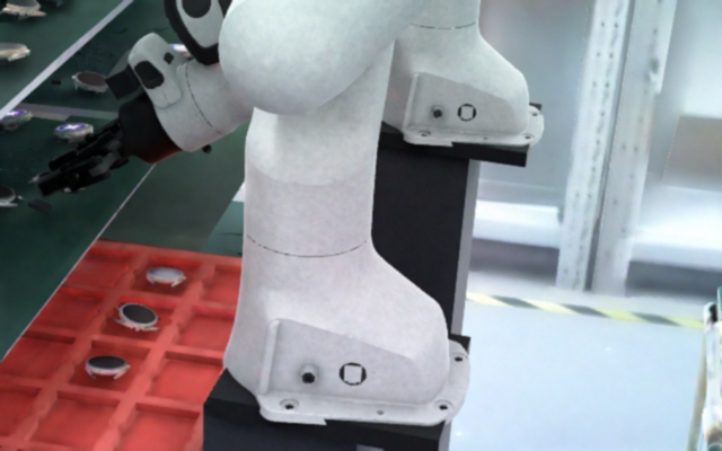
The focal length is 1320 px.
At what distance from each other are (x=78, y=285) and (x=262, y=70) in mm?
772

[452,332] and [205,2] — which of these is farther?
[452,332]

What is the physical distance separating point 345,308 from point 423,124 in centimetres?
60.8

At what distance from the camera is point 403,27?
997mm

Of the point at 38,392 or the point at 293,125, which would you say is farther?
the point at 38,392

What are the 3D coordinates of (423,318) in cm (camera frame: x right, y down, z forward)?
(5.4, 8.1, 114.9)

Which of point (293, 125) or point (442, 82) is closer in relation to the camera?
point (293, 125)

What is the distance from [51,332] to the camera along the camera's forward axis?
5.069 feet

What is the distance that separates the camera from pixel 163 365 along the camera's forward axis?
151.5 centimetres

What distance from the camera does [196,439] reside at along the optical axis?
4.527ft

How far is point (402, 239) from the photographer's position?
5.766ft

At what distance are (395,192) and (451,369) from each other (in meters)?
0.561

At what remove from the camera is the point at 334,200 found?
107.7cm

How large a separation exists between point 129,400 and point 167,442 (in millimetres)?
76

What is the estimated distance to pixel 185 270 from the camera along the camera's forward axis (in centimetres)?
171.4

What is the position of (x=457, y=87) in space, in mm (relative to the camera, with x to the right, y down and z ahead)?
(121, -173, 1655)

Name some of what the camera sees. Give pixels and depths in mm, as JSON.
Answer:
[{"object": "watch", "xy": [68, 130], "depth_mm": 1631}]

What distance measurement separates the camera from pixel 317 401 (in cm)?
113.8
